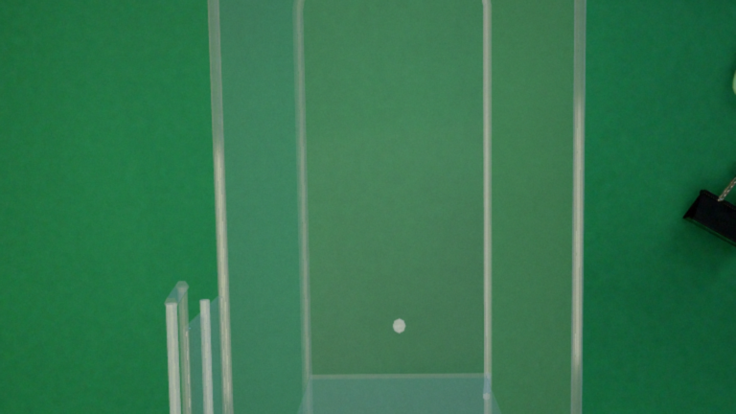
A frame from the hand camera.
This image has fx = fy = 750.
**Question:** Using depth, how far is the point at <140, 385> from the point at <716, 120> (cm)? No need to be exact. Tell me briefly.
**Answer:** Roughly 15 cm in a straight line.

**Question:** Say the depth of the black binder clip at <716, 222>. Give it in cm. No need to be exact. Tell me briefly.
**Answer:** 18 cm or so.

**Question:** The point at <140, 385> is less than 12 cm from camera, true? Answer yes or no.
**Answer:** no

